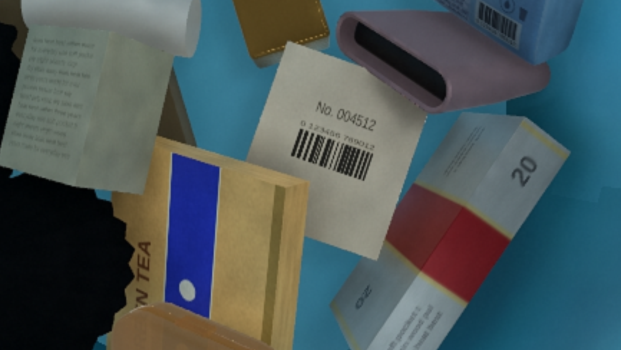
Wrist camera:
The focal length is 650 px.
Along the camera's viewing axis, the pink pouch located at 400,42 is 196 millimetres out.
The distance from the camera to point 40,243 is 195 millimetres.
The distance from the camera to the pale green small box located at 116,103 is 199 millimetres.
